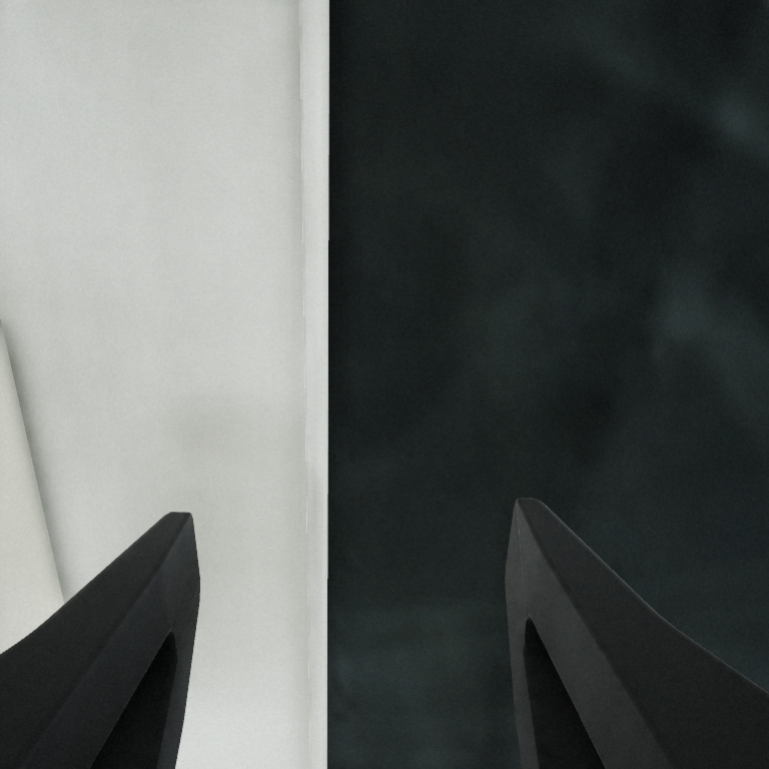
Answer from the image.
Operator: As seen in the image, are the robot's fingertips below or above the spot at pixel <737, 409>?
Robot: Below
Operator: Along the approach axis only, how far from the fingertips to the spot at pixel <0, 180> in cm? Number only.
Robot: 4.9
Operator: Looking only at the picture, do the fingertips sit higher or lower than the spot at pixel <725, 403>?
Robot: Lower
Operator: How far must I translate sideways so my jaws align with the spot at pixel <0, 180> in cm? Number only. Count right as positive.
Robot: -5.6
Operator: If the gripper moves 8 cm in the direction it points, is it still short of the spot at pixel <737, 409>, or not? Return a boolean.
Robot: False
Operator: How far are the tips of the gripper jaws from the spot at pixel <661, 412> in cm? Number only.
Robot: 7.8
